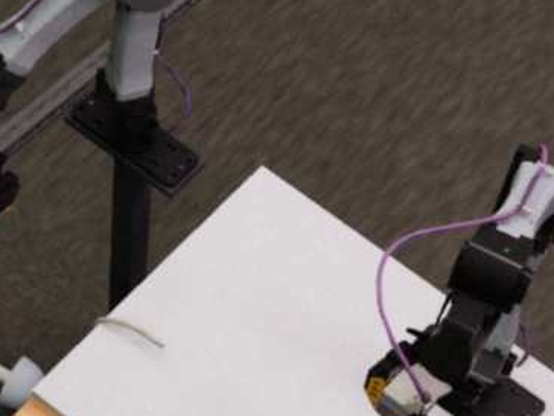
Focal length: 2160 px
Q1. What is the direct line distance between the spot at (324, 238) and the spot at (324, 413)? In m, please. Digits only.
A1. 0.29

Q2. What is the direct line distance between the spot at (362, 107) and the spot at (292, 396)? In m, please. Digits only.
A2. 1.13

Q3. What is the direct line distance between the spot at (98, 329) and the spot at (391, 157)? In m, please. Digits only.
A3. 1.08

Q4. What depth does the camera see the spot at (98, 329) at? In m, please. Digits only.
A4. 3.00

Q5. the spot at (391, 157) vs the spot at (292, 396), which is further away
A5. spot at (391, 157)

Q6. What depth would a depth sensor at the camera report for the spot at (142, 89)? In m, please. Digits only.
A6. 3.03

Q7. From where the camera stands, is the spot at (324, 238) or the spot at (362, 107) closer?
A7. spot at (324, 238)

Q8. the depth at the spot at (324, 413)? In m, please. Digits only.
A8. 2.95

